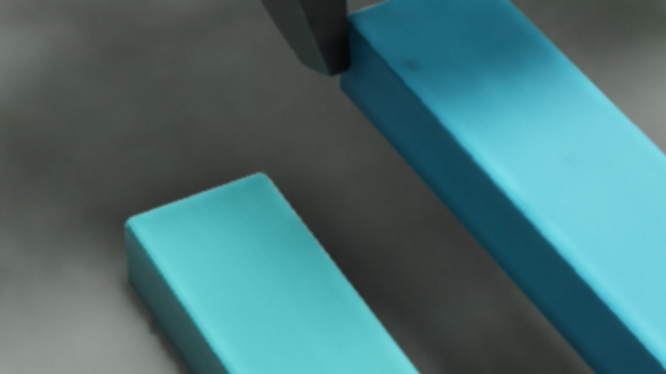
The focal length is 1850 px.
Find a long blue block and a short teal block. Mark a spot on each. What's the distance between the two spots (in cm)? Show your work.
Long blue block: pixel (658, 335), depth ~ 25.2 cm
Short teal block: pixel (308, 340), depth ~ 29.0 cm
Offset across the image ~ 5.2 cm
Depth offset = 29.0 - 25.2 = 3.8 cm
Straight-line distance = sqrt(offset across the image**2 + depth offset**2) = sqrt(5.2**2 + 3.8**2) = 6.4 cm
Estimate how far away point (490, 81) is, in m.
0.281
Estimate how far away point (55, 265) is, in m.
0.315
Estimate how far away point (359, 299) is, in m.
0.297
